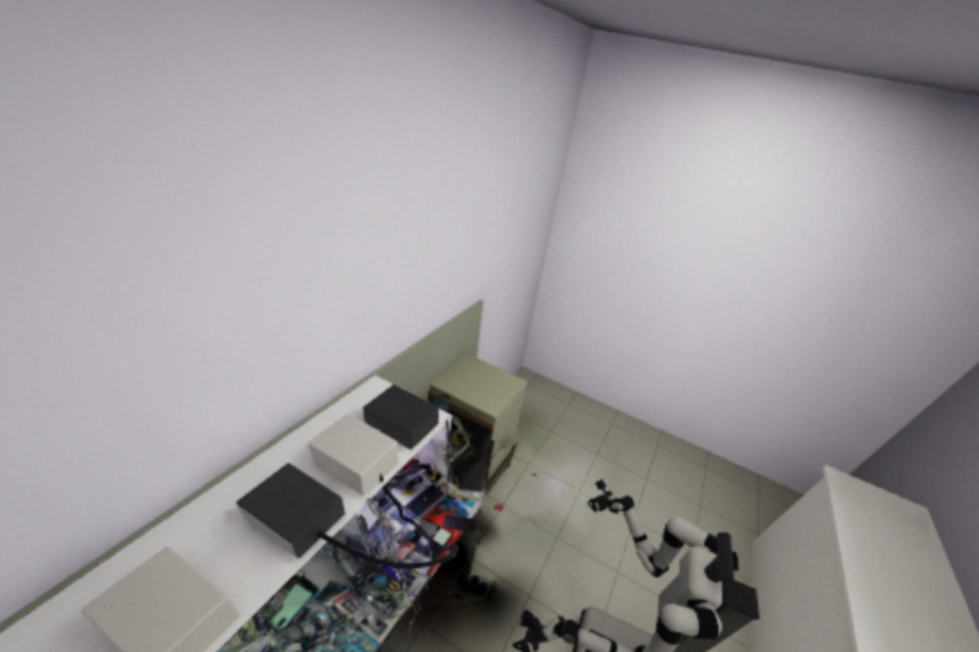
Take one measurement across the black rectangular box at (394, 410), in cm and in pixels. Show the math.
True size ≈ 27.3 cm
Edge pixels: (374, 398), (429, 432)
Apparent size = √((429 - 374)² + (432 - 398)²) = 65 px
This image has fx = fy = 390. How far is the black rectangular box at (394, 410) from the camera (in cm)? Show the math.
Distance from the camera = focal length × true size / apparent size = 390 × 27.3 / 65 = 163.8 cm
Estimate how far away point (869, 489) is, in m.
2.36
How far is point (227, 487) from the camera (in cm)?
135.9
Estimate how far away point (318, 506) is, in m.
1.25
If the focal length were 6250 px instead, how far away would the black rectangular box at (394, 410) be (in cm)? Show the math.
Distance from the camera = focal length × true size / apparent size = 6250 × 27.3 / 65 = 2625.0 cm
